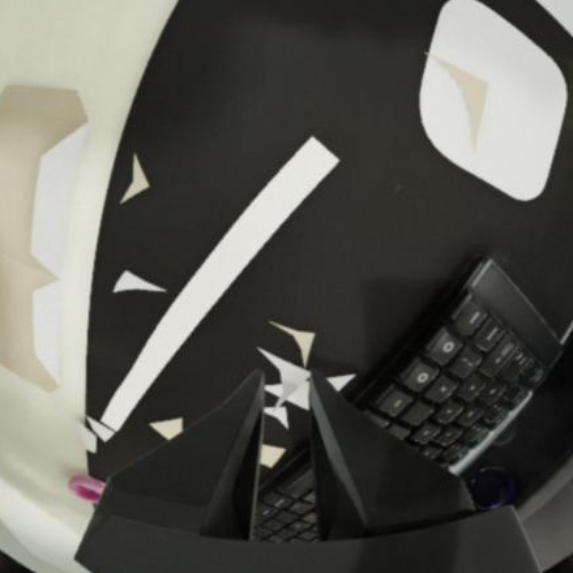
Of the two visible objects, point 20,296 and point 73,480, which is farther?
point 73,480

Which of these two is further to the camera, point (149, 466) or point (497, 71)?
point (497, 71)

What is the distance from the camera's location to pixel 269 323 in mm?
137

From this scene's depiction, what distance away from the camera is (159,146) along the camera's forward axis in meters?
0.106

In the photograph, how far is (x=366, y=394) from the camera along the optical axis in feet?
0.480

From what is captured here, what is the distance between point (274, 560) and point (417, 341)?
0.122 metres

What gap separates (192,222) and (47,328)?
0.109m

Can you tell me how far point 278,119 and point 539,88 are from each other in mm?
135

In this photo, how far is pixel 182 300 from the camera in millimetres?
130

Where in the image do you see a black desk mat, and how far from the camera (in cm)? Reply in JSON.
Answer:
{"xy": [259, 16], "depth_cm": 8.7}

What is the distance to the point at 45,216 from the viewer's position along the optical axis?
0.109 m

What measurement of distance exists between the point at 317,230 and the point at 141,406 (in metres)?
0.138

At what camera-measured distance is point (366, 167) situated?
0.112 meters

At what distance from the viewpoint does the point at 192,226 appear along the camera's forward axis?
0.119m

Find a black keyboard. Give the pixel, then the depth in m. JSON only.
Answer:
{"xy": [450, 406], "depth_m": 0.141}

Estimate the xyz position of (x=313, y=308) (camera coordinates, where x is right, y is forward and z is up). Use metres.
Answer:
(0.012, 0.135, -0.010)

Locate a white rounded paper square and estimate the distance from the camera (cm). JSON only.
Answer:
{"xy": [522, 155], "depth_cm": 10.8}

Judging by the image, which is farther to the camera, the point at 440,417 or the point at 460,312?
the point at 440,417

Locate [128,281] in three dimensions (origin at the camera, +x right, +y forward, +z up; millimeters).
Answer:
(-71, 125, 3)

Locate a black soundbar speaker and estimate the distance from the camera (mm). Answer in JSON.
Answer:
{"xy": [542, 456], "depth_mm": 136}

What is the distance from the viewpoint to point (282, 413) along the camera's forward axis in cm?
15.7
